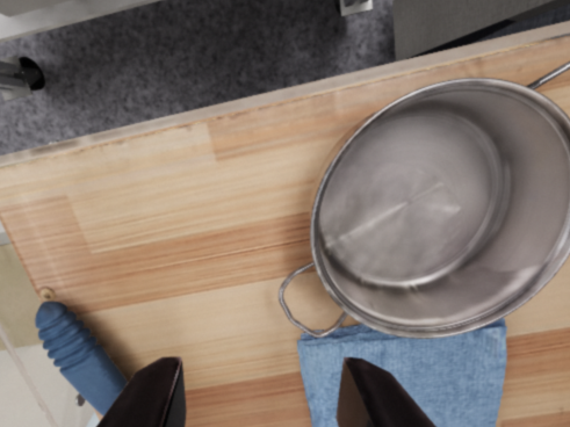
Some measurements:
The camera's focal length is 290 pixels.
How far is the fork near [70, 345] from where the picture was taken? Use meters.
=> roughly 0.130 m
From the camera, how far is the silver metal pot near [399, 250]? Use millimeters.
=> roughly 147 mm
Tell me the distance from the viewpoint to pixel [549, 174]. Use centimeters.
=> roughly 12.2 cm
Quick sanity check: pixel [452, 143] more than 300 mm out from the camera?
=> no
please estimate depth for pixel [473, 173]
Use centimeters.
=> roughly 13.9 cm
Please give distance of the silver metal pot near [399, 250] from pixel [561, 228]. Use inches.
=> roughly 2.2 in
